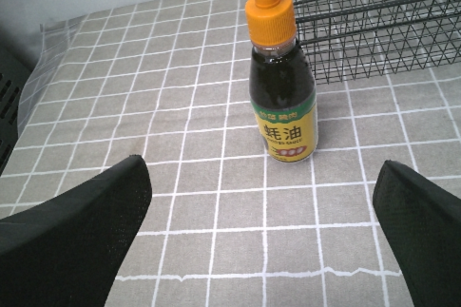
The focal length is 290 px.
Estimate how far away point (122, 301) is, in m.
0.247
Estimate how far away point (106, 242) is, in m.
0.090
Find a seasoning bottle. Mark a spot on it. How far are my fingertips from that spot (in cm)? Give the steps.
Where the fingertips would meet: at (263, 178), depth ≈ 11.9 cm
Seasoning bottle: at (286, 85), depth ≈ 20.3 cm
Forward = object depth - fingertip depth = 20.3 - 11.9 = 8.4 cm
Right of the fingertips ≈ 1.6 cm
Down from the fingertips ≈ -5.9 cm
Distance = √(forward² + right² + down²) = √(8.4² + 1.6² + (-5.9)²) = 10.4 cm
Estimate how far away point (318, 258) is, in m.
0.239
